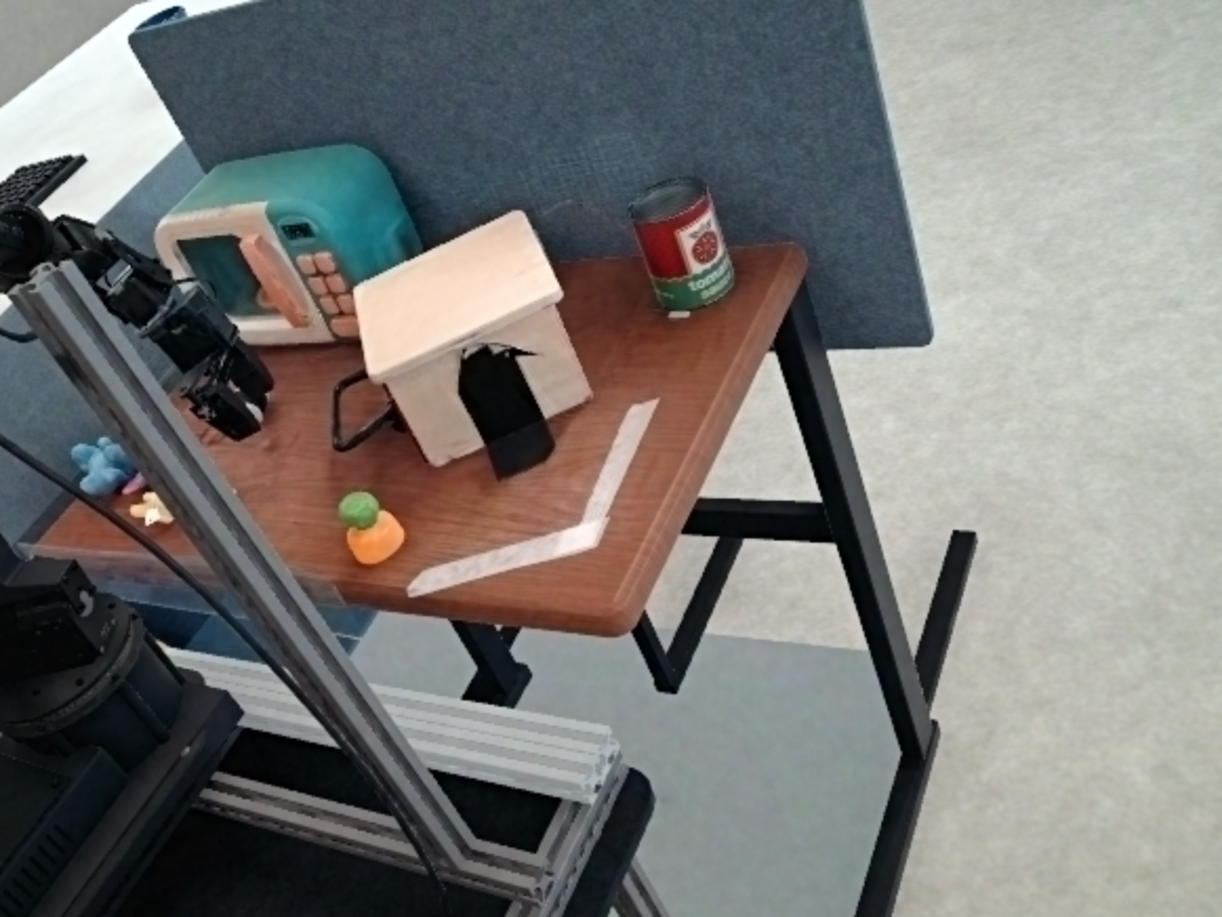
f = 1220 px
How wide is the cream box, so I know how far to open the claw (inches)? It's about 5.1 in across.
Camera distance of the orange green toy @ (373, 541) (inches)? It's 33.4 in away.
